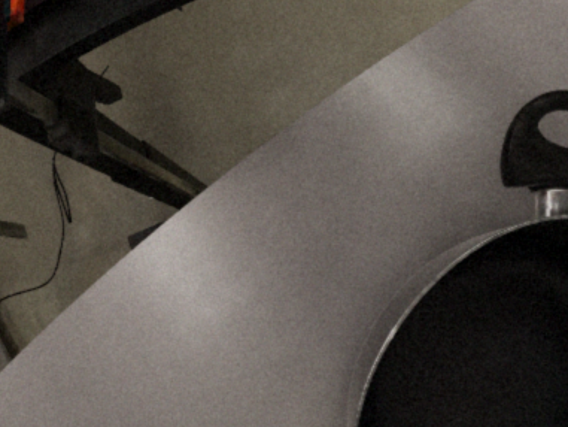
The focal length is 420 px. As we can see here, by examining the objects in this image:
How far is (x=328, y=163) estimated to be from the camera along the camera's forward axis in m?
0.313

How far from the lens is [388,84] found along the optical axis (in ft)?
1.042

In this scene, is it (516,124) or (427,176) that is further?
(427,176)

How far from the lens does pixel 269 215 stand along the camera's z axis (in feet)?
1.024

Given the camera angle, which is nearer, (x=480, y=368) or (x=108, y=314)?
(x=480, y=368)

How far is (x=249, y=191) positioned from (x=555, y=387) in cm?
29.2

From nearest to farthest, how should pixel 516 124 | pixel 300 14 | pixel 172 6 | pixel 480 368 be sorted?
pixel 516 124
pixel 172 6
pixel 480 368
pixel 300 14

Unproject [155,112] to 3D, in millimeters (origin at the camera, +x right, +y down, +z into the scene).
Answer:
(-432, -333, 1331)

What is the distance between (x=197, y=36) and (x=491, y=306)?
1357 mm

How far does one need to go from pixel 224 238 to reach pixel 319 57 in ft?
3.707

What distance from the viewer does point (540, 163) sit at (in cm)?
19.3

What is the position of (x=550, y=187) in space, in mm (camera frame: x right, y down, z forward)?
(146, -15, 198)

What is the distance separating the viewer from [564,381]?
0.266 m

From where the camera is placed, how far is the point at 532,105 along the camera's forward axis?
0.193 m

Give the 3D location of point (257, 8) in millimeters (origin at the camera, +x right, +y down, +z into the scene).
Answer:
(-107, -717, 1352)

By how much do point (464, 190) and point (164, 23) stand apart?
4.594 ft

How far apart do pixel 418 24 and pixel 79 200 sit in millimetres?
1299

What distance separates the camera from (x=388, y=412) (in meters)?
0.280

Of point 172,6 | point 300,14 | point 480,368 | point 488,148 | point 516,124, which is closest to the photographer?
point 516,124

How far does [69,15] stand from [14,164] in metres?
1.453

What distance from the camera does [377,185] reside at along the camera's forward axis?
1.007ft

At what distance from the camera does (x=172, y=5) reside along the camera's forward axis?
229mm
